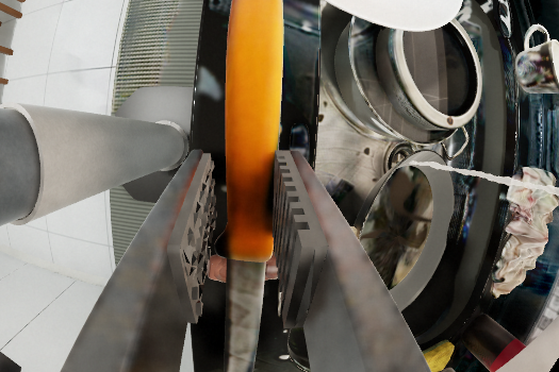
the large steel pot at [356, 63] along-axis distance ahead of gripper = 24 centimeters
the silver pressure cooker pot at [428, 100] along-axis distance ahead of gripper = 19 centimeters
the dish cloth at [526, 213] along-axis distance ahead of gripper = 8 centimeters
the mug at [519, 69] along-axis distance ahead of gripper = 16 centimeters
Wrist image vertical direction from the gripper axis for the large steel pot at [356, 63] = up
